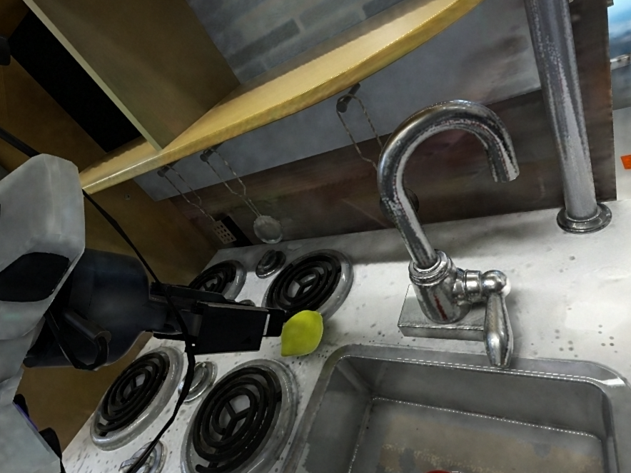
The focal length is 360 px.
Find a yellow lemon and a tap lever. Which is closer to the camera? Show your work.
Yellow lemon: pixel (296, 344), depth ≈ 37.8 cm
Tap lever: pixel (502, 354), depth ≈ 26.7 cm
Depths: 26.7 < 37.8
Closer: tap lever
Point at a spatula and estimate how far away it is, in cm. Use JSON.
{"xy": [212, 225], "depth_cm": 53.2}
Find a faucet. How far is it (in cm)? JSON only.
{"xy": [437, 117], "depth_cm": 23.1}
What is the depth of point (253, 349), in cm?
26.5
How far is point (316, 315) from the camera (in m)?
0.392
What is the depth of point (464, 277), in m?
0.300
